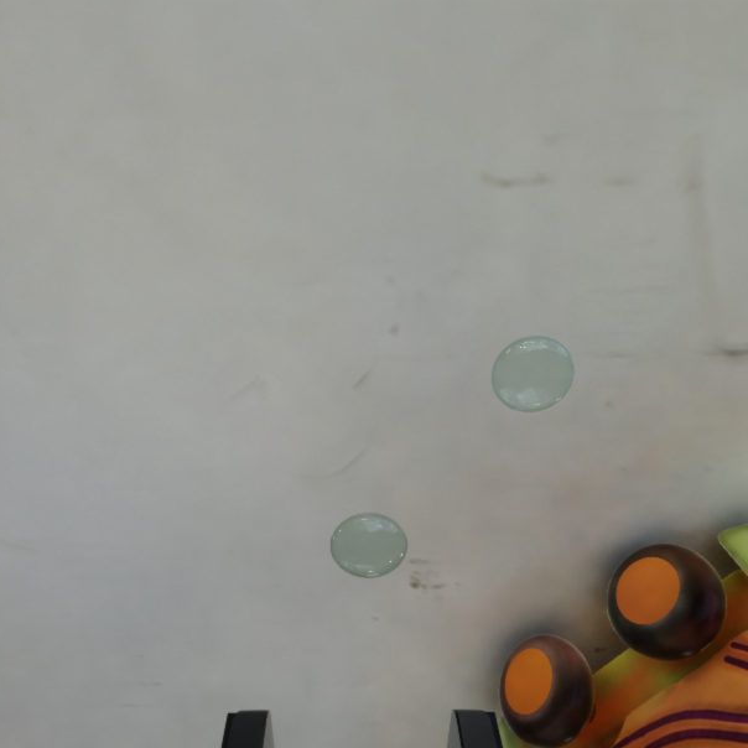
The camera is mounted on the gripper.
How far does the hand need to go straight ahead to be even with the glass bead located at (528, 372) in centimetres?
4.7 cm.
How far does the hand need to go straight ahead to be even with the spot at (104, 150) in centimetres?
5.6 cm.
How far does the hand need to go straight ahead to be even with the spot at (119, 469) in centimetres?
5.6 cm.
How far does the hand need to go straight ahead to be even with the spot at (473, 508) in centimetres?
5.6 cm.
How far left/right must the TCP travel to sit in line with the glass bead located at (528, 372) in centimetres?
3.7 cm right.
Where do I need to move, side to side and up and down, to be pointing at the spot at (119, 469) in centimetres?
6.2 cm left, 2.3 cm up.
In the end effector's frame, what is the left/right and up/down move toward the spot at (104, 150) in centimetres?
5.1 cm left, 10.0 cm up.
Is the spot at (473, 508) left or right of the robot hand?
Right.
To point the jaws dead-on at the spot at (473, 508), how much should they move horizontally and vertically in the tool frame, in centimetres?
3.1 cm right, 1.1 cm up.
